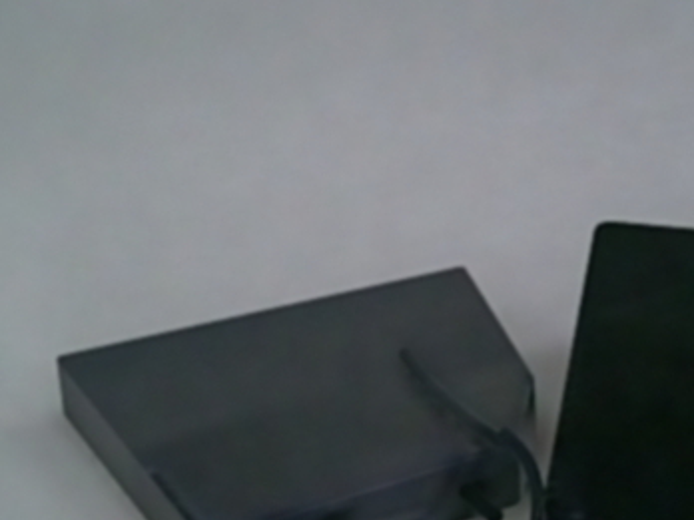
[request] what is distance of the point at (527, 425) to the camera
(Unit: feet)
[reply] Approximately 4.2 ft.
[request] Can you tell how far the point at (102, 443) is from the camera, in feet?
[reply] Approximately 4.3 ft.
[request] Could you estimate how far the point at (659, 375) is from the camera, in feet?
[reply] Approximately 4.1 ft.
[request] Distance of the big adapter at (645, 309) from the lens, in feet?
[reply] Approximately 4.2 ft.
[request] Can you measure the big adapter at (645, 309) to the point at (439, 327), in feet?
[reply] Approximately 0.3 ft.
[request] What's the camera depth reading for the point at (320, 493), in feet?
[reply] Approximately 4.1 ft.
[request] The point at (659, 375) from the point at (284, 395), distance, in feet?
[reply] Approximately 0.5 ft.
